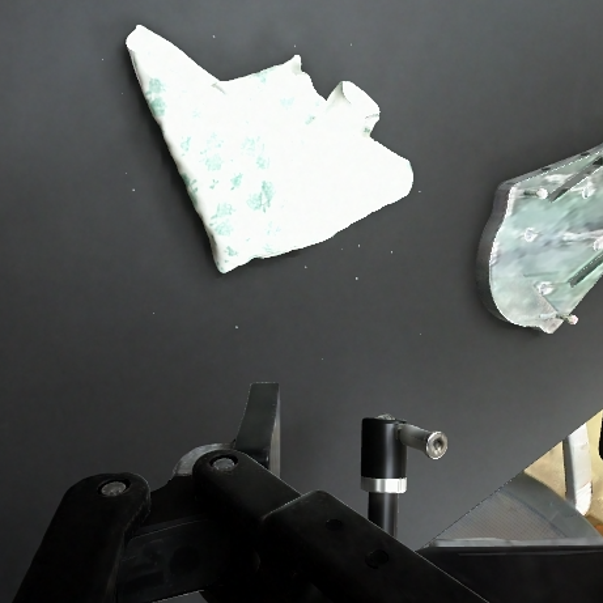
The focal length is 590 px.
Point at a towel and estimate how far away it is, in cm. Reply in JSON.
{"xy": [254, 147], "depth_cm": 43.1}
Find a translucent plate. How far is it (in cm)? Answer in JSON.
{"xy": [567, 219], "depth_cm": 66.1}
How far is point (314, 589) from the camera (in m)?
0.091
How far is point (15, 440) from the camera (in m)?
0.425
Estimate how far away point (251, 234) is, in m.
0.448
